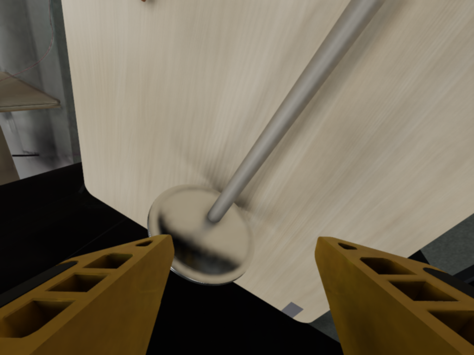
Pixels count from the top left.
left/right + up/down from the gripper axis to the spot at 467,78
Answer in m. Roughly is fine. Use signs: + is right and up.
0.20, 0.08

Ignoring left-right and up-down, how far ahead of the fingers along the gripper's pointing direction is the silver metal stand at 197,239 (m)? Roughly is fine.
0.09

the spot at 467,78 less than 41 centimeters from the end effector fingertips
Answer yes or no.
Yes.

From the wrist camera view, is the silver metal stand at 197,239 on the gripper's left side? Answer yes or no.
Yes.

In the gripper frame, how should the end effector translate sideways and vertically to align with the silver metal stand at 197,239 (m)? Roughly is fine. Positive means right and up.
-0.05, -0.08

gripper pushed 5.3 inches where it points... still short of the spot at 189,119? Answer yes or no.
Yes.

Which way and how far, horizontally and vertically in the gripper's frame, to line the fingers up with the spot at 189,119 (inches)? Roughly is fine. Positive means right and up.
-3, 1

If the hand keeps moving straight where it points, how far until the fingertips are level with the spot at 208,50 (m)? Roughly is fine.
0.20

